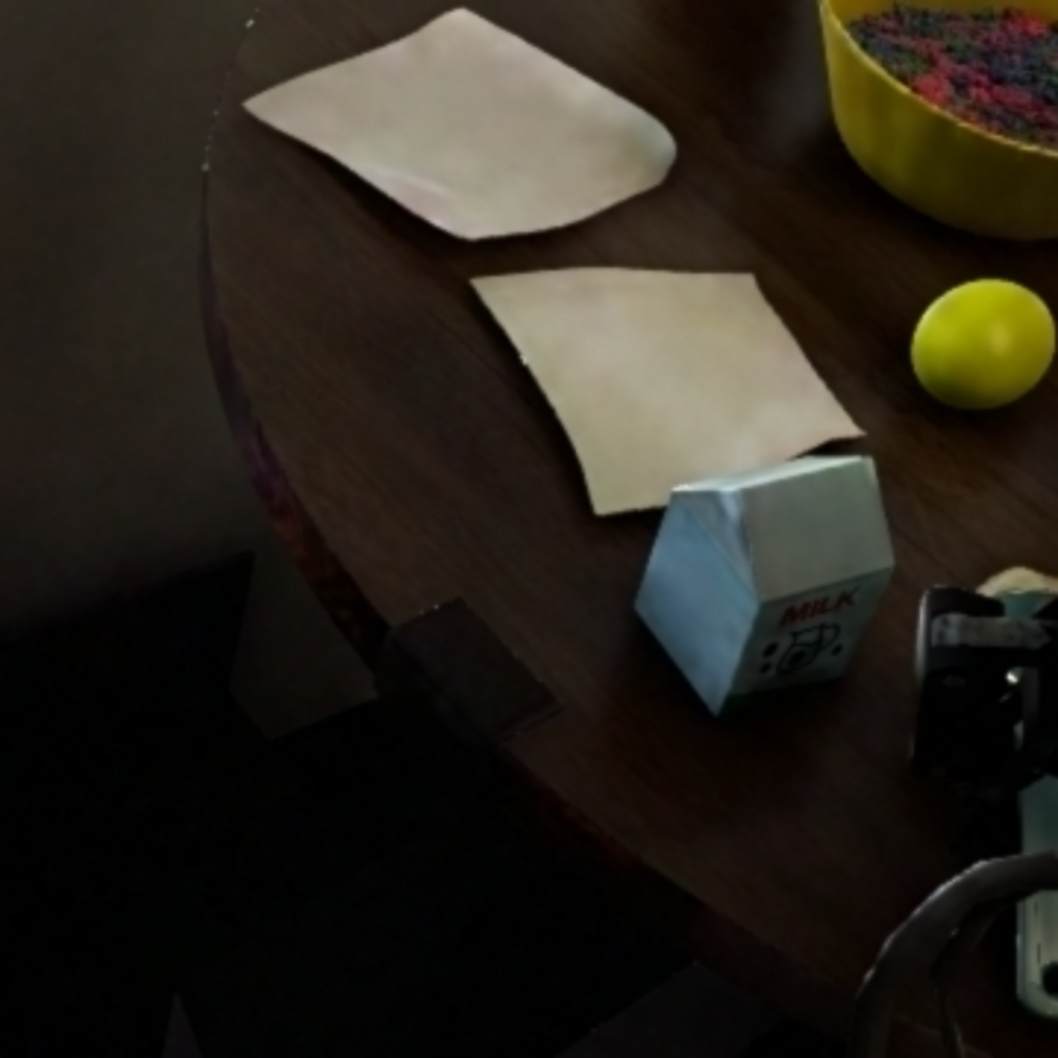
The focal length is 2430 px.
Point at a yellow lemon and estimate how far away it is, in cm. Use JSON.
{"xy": [953, 362], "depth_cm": 86.3}
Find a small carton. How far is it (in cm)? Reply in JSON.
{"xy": [771, 601], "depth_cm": 71.4}
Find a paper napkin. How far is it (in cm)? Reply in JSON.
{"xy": [650, 415], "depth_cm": 82.8}
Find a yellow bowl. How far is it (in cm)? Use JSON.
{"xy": [918, 154], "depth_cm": 93.9}
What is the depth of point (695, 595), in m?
0.740
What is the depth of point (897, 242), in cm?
95.9
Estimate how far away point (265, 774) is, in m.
2.030
